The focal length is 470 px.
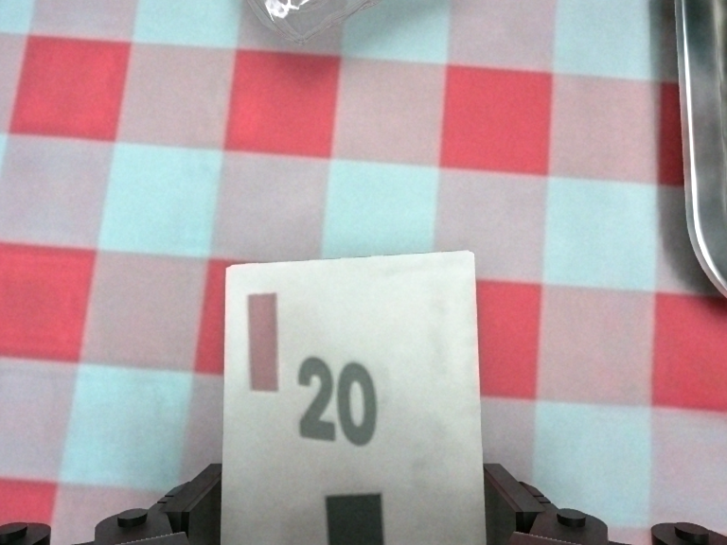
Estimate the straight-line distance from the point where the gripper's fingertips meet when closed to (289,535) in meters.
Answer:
0.027

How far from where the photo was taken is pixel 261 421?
10.9 centimetres

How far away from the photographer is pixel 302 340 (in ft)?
0.366

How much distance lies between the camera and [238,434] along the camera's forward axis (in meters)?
0.109

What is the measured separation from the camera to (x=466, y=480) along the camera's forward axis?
0.357 feet

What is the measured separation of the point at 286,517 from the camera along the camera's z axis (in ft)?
0.352

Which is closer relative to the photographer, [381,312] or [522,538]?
[522,538]

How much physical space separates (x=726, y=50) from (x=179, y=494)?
23.0 cm

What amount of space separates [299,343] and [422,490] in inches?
1.72

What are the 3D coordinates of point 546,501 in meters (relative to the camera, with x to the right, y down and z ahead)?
(0.043, 0.053, 0.111)

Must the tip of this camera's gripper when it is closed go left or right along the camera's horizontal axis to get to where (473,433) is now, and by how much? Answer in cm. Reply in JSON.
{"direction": "right", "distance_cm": 2.8}

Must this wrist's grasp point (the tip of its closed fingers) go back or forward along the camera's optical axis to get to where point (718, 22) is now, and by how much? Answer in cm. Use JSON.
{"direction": "forward", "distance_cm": 4.7}

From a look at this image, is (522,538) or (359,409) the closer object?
(522,538)

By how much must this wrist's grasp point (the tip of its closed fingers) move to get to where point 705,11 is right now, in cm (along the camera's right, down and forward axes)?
(11.8, -15.1, 3.2)

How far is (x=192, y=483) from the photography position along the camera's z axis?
0.363 feet

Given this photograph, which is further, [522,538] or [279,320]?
[279,320]

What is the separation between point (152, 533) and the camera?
0.082 metres

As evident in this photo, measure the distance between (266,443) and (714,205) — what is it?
155 millimetres

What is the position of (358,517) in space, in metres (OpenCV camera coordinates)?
(-0.001, 0.056, 0.108)

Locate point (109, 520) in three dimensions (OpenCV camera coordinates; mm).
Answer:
(-47, 46, 88)

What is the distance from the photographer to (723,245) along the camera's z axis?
15.2 centimetres

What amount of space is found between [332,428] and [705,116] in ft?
0.512

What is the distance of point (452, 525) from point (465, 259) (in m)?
0.061

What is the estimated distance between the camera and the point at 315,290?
11.3cm

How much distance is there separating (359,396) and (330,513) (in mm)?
27
